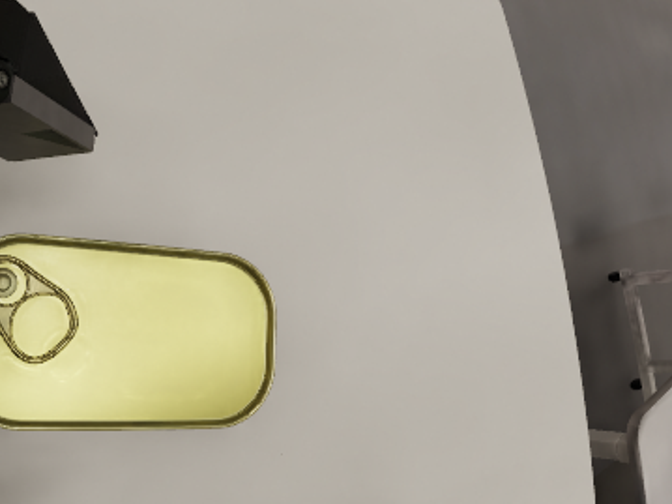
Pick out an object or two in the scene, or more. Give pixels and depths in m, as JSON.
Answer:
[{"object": "rectangular can", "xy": [88, 328], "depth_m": 0.173}]

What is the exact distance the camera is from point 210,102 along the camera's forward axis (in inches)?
10.18

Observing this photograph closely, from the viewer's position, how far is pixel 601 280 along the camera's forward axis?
1.735 metres

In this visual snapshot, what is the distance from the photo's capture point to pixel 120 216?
0.232 m

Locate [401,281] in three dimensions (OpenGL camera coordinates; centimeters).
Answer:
(3.2, -1.5, -30.4)

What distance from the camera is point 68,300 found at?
0.169 metres

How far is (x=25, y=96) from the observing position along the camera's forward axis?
0.380 feet

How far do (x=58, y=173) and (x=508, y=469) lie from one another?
0.283 m

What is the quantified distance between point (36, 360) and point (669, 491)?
73.5 centimetres

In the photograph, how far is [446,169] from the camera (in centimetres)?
33.0

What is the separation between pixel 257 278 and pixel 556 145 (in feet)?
5.405

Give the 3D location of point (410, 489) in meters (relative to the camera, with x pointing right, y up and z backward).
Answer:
(0.038, -0.119, -0.292)

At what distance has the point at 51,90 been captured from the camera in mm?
127

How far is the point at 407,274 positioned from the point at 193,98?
0.439 ft

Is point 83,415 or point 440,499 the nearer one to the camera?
point 83,415

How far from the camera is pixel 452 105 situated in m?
0.339

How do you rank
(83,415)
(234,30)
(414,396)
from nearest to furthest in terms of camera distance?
(83,415) → (234,30) → (414,396)
